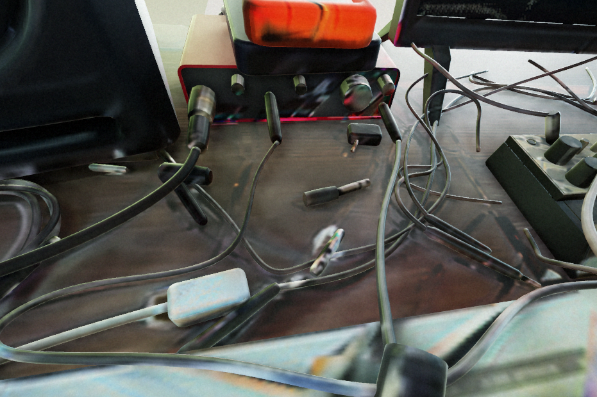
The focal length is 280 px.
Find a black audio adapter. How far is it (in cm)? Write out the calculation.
Position in the image: (363, 130)
Edges: (347, 139), (380, 129)
Size in pixels = √((380 − 347)² + (139 − 129)²) = 34 px
Actual size ≈ 2.8 cm
Distance from the camera = focal length × actual size / size in pixels = 280 × 2.8 / 34 = 23.1 cm
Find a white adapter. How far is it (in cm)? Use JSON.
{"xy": [220, 285], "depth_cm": 13.2}
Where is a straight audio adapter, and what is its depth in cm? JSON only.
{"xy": [324, 194], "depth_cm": 18.0}
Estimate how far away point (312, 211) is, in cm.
18.3
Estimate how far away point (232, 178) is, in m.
0.194
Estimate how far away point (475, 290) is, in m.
0.159
